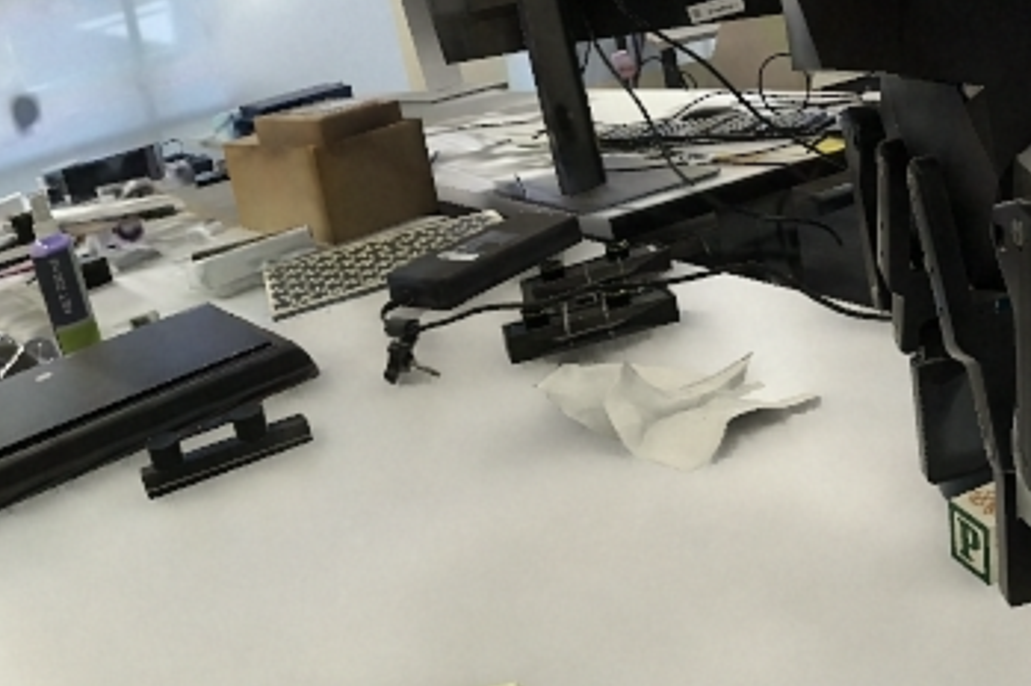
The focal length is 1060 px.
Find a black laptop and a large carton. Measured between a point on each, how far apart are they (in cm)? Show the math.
Black laptop: pixel (178, 388), depth: about 76.6 cm
Large carton: pixel (350, 205), depth: about 133.2 cm
Gap in the image plane: about 18.1 cm
Depth gap = 133.2 - 76.6 = 56.6 cm
Straight-line distance = sqrt(gap in the image plane^2 + depth gap^2) = sqrt(18.1^2 + 56.6^2) = 59.4 cm
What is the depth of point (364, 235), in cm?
135.1
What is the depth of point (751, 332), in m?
0.76
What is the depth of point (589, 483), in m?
0.58
